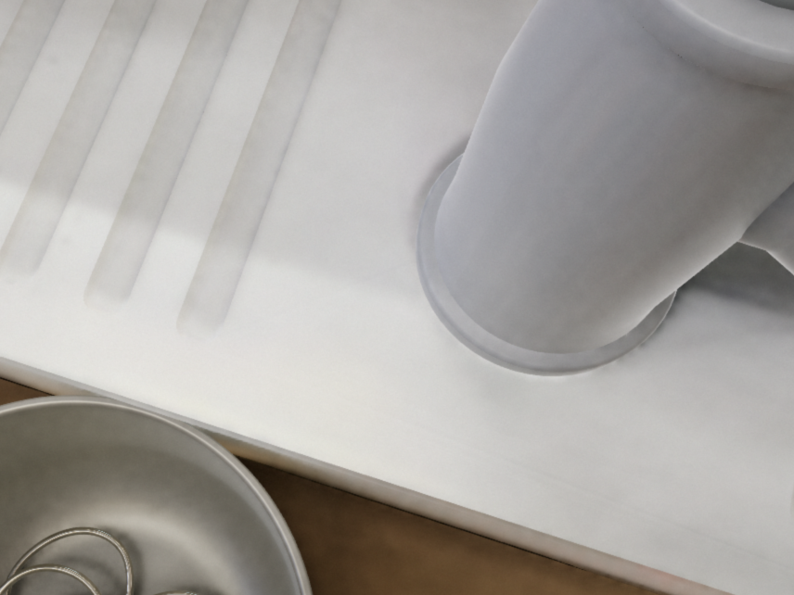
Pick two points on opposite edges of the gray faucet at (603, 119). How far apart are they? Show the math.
Actual size ≈ 3.3 cm
Endpoints: (502, 59), (759, 213)
Size in the image = √((759 - 502)² + (213 - 59)²) = 300 px
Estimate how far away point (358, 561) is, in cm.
21.7
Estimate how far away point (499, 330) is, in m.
0.12
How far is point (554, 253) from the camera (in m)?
0.09
